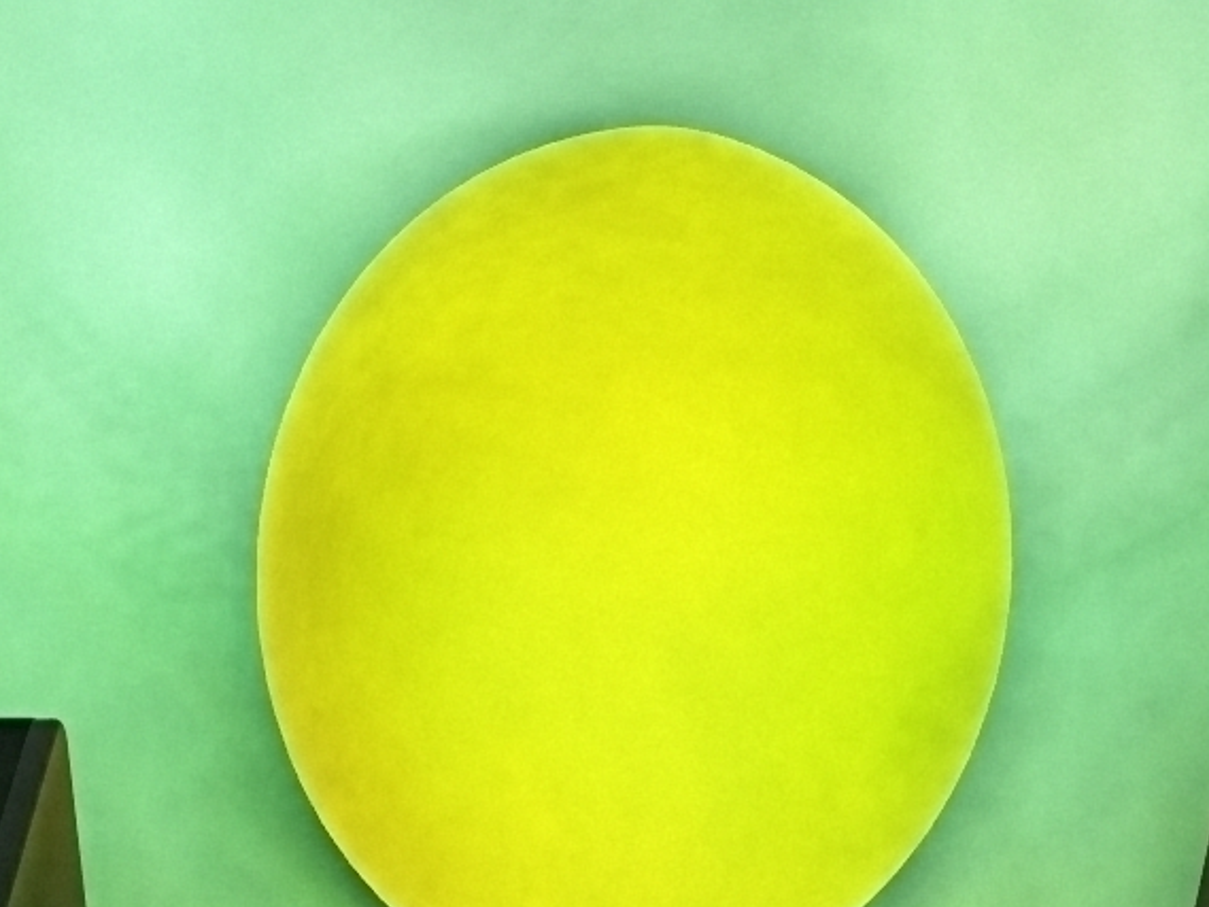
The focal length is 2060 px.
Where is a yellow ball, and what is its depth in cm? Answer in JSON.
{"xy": [559, 438], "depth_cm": 11.6}
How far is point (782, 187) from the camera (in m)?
0.125
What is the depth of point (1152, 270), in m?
0.158
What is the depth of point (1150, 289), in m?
0.159
